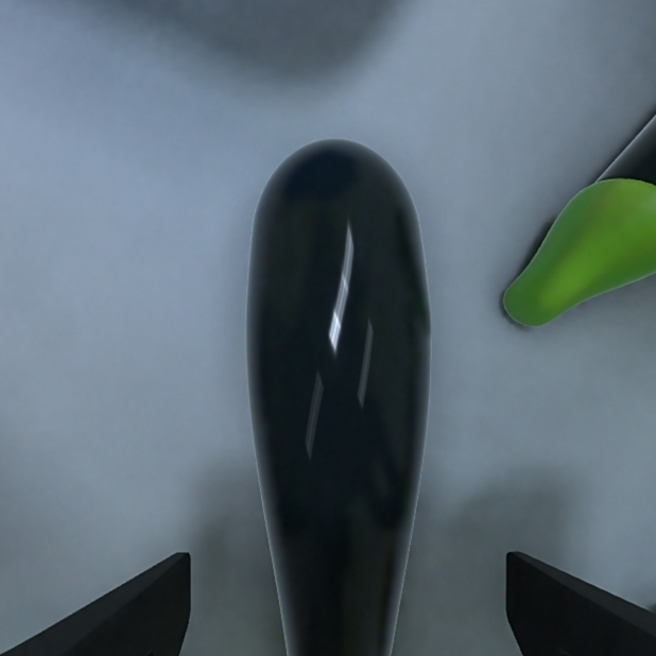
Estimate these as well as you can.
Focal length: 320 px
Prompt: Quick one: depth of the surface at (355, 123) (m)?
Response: 0.098

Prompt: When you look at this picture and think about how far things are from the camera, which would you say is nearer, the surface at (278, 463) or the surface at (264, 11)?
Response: surface at (278, 463)

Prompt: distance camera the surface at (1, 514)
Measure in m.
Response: 0.117

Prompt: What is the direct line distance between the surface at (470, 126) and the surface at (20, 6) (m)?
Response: 0.162

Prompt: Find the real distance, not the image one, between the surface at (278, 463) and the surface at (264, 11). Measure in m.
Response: 0.134

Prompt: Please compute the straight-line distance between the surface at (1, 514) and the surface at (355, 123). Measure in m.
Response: 0.182

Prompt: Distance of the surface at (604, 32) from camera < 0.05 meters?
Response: no

